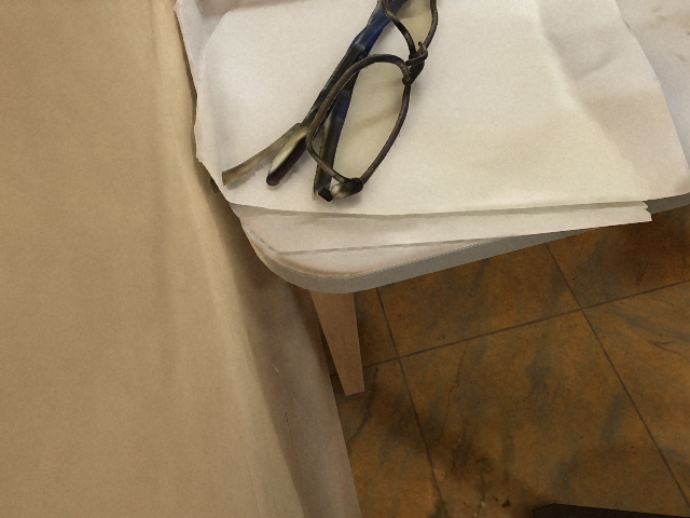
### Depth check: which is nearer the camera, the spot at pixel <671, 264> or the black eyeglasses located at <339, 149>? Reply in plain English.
The black eyeglasses located at <339, 149>.

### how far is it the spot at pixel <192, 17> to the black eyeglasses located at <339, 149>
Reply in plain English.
Estimated: 11.9cm.

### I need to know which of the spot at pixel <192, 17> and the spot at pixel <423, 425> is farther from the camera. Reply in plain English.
the spot at pixel <423, 425>

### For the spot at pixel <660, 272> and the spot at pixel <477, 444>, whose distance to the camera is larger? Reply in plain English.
The spot at pixel <660, 272> is the farther one.

